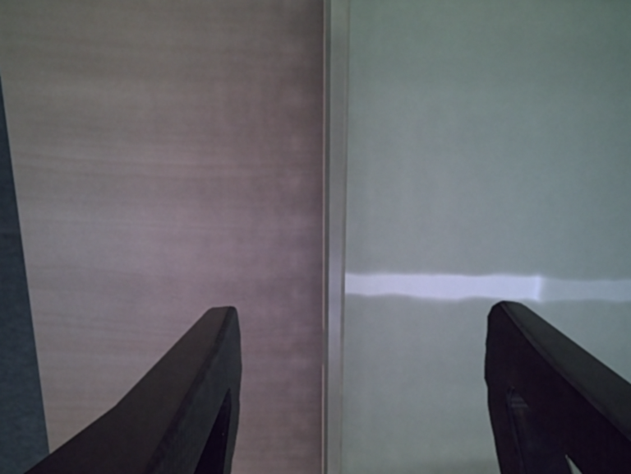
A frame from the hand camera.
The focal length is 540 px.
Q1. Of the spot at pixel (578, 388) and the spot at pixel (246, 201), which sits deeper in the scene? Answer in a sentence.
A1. I think the spot at pixel (246, 201).

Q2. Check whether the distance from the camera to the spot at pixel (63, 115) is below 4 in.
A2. no

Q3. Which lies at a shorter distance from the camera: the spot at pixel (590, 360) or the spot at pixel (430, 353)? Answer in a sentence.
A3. The spot at pixel (590, 360) is closer.

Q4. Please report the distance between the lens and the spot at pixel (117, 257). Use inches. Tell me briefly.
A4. Maybe 8.0 in.

